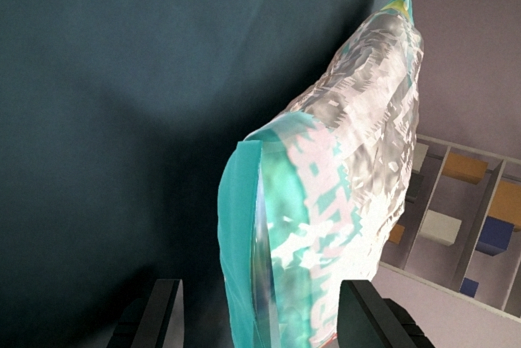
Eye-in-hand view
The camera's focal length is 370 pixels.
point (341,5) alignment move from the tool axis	Right by 50 millimetres / up by 101 millimetres
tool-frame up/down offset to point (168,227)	Up by 18 millimetres
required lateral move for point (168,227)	Left
